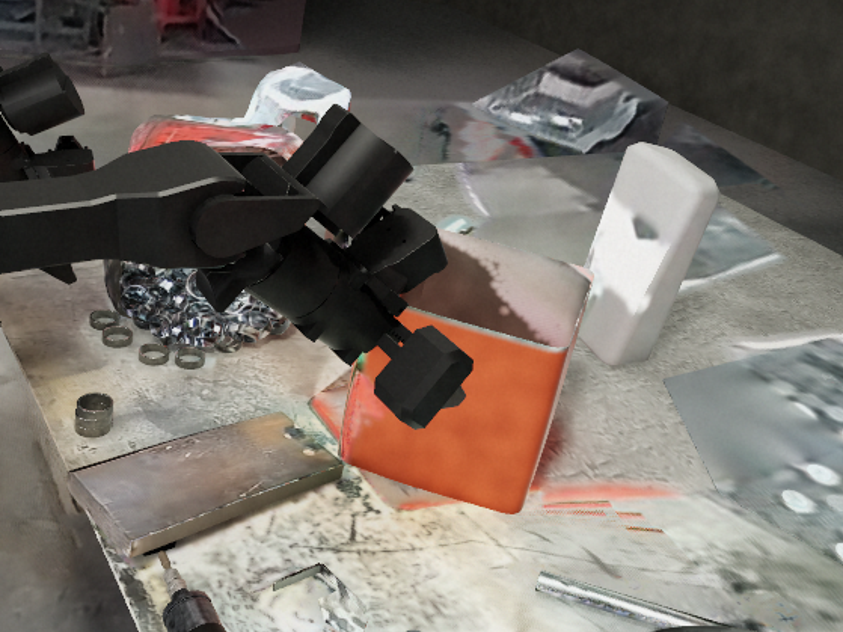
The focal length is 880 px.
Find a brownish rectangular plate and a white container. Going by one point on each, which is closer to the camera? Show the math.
Brownish rectangular plate: at (213, 469), depth ≈ 93.3 cm
White container: at (659, 198), depth ≈ 128.8 cm
Comparison: 93.3 < 128.8
Closer: brownish rectangular plate
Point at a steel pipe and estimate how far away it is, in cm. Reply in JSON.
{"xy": [640, 611], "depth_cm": 90.0}
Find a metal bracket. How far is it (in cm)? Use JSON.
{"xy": [353, 617], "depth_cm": 83.2}
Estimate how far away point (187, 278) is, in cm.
119.9
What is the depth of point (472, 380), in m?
0.955
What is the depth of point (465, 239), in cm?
114.7
